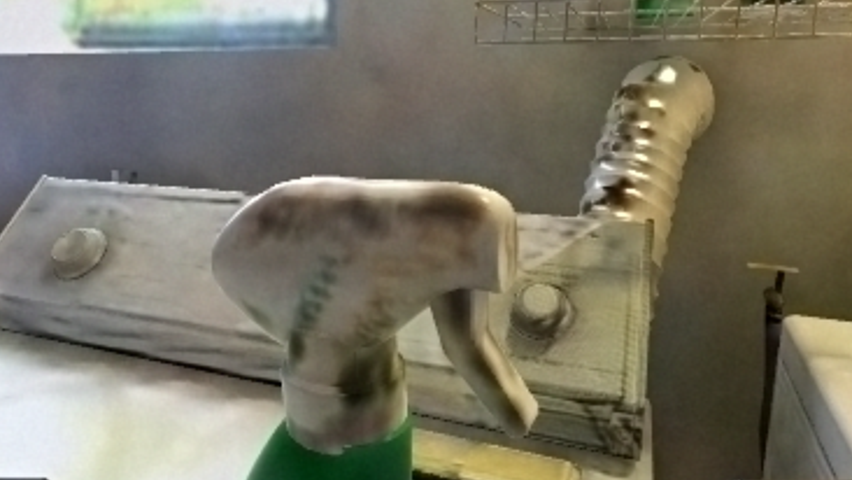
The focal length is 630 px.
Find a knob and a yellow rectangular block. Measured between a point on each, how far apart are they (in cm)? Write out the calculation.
Knob: at (541, 320), depth ≈ 50.6 cm
Yellow rectangular block: at (450, 455), depth ≈ 45.8 cm
Gap across the image ≈ 11.8 cm
Depth gap = 50.6 − 45.8 = 4.8 cm
Total distance = √(gap across the image² + depth gap²) = √(11.8² + 4.8²) = 12.7 cm
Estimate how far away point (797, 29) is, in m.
0.744
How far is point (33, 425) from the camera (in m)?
0.544
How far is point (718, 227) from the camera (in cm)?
81.1
